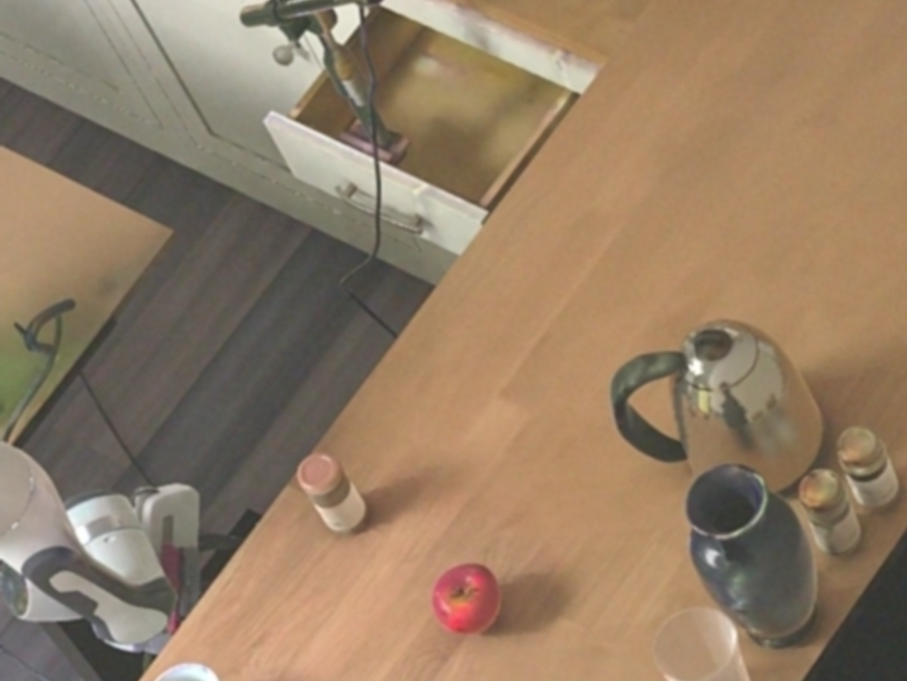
The distance between the lens and the clear cup at 701,638 is 4.38 metres.
In reality, the dark blue vase at 775,549 is 0.12 metres wide.
The estimated depth of the dark blue vase at 775,549 from the camera is 4.28 metres.
